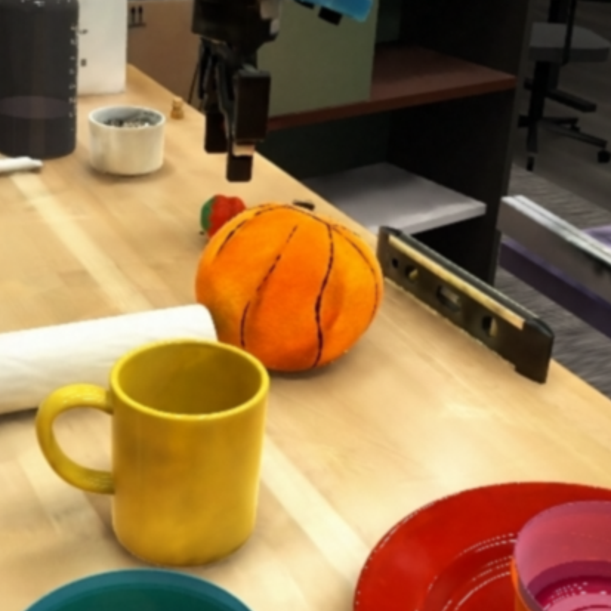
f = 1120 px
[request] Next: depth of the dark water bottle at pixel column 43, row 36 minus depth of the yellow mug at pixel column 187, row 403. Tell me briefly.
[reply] About 46.9 cm.
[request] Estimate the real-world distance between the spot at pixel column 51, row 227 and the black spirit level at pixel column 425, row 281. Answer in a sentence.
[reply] I'd say 35.5 cm.
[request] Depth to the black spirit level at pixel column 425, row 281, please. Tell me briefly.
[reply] Approximately 93.8 cm.
